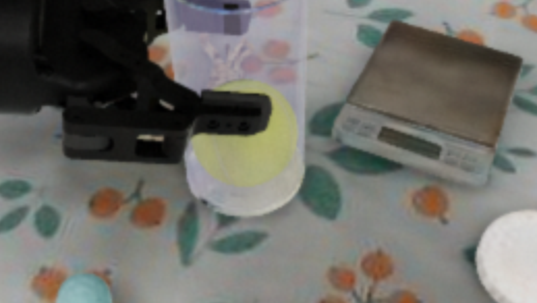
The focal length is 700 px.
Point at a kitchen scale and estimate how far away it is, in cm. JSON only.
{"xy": [401, 106], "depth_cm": 47.9}
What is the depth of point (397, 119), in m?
0.479
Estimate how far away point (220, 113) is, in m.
0.353
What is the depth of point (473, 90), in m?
0.490
